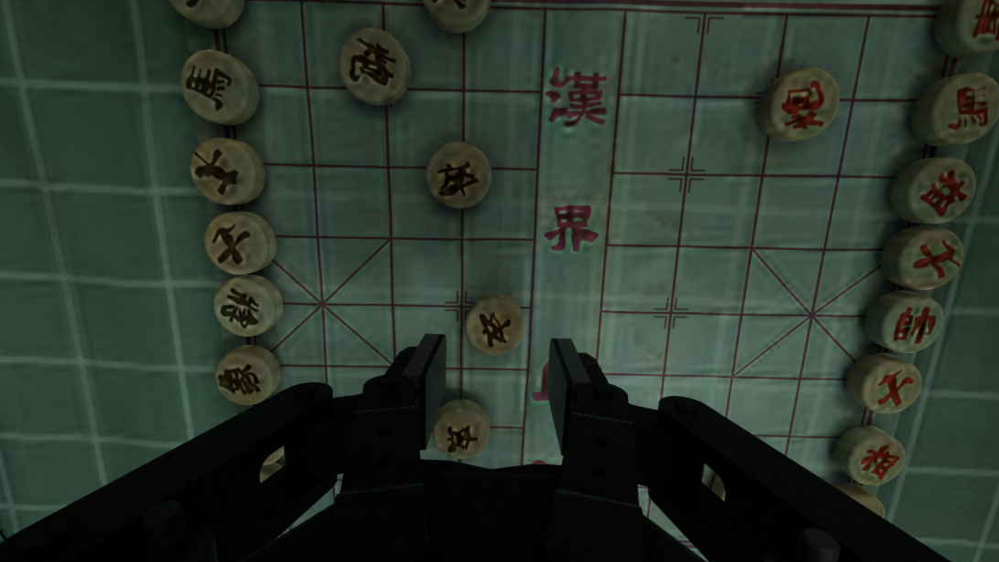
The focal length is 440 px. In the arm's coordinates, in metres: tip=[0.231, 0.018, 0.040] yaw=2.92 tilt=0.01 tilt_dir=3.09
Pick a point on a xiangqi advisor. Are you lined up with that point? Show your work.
Xiangqi advisor: pixel (244, 242)
Going straight down, the gripper lands at: (497, 336)
Offset right in the image ≈ -0.101 m
Offset up in the image ≈ 0.036 m
Image right, in the arm's axes = (cos(yaw), sin(yaw)) = (cos(2.92), sin(2.92)) = (-0.976, 0.220)
Image up, in the arm's axes = (-sin(yaw), cos(yaw)) = (-0.220, -0.976)
Move = offset right · image right + offset up · image up = -0.101 · (-0.976, 0.220) + 0.036 · (-0.220, -0.976) = (0.091, -0.057) m
Goal = tip + move = (0.231, 0.018) + (0.091, -0.057) = (0.322, -0.039) m
Length of the move = √(0.091² + (-0.057)²) = 0.107 m
Lined up (within 0.02 m)? 0.107 ≥ 0.02, so no
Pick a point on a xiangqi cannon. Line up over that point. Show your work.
Xiangqi cannon: pixel (374, 80)
Going straight down, the gripper lands at: (497, 336)
Offset right in the image ≈ -0.048 m
Offset up in the image ≈ 0.096 m
Image right, in the arm's axes = (cos(yaw), sin(yaw)) = (cos(2.92), sin(2.92)) = (-0.976, 0.220)
Image up, in the arm's axes = (-sin(yaw), cos(yaw)) = (-0.220, -0.976)
Move = offset right · image right + offset up · image up = -0.048 · (-0.976, 0.220) + 0.096 · (-0.220, -0.976) = (0.026, -0.104) m
Goal = tip + move = (0.231, 0.018) + (0.026, -0.104) = (0.257, -0.086) m
Length of the move = √(0.026² + (-0.104)²) = 0.107 m
Lined up before moving (within 0.02 m)? 0.107 ≥ 0.02, so no
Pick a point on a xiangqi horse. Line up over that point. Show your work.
Xiangqi horse: pixel (974, 97)
Going straight down, the gripper lands at: (497, 336)
Offset right in the image ≈ 0.169 m
Offset up in the image ≈ 0.097 m
Image right, in the arm's axes = (cos(yaw), sin(yaw)) = (cos(2.92), sin(2.92)) = (-0.976, 0.220)
Image up, in the arm's axes = (-sin(yaw), cos(yaw)) = (-0.220, -0.976)
Move = offset right · image right + offset up · image up = 0.169 · (-0.976, 0.220) + 0.097 · (-0.220, -0.976) = (-0.186, -0.057) m
Goal = tip + move = (0.231, 0.018) + (-0.186, -0.057) = (0.045, -0.039) m
Length of the move = √((-0.186)² + (-0.057)²) = 0.195 m
Lined up before moving (within 0.02 m)? 0.195 ≥ 0.02, so no
